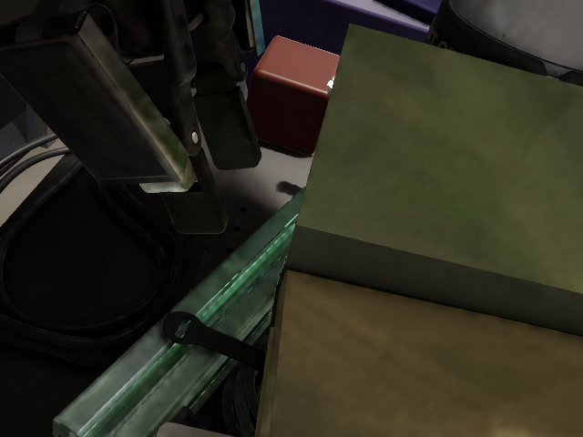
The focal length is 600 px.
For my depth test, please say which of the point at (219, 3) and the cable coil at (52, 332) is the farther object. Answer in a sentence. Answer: As for the point at (219, 3) and the cable coil at (52, 332), the farther away is the cable coil at (52, 332).
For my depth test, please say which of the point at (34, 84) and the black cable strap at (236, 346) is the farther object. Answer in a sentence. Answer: As for the point at (34, 84) and the black cable strap at (236, 346), the farther away is the black cable strap at (236, 346).
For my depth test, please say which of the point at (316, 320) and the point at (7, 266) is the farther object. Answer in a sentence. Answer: As for the point at (316, 320) and the point at (7, 266), the farther away is the point at (7, 266).
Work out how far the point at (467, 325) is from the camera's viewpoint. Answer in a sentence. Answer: From where the picture was taken, the point at (467, 325) is about 331mm away.
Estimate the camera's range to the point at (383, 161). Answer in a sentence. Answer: Seen from the camera, the point at (383, 161) lies at a depth of 315mm.
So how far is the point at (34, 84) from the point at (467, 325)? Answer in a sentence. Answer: The straight-line distance between the point at (34, 84) and the point at (467, 325) is 254mm.
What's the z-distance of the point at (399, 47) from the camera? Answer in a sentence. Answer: The depth of the point at (399, 47) is 297mm.
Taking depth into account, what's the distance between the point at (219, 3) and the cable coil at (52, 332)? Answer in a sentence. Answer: In the real scene, the point at (219, 3) and the cable coil at (52, 332) are separated by 215mm, point to point.
